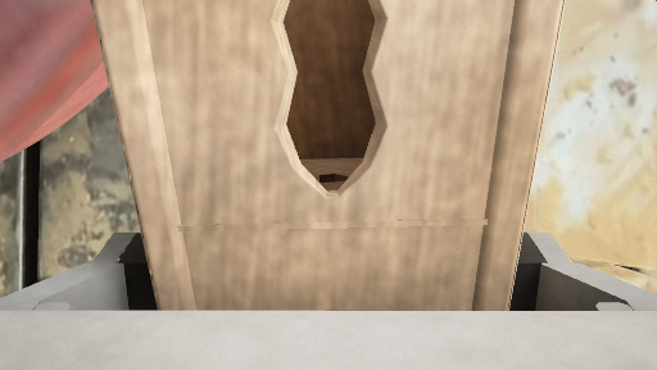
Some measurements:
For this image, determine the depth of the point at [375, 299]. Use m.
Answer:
Around 0.125 m
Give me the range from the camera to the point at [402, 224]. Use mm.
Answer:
Around 120 mm
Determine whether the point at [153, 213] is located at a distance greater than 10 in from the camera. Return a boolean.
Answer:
False
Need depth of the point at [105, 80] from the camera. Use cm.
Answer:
Around 46.9 cm
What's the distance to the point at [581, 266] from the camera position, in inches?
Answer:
Around 5.0 in
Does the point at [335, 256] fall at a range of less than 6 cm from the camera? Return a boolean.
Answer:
False
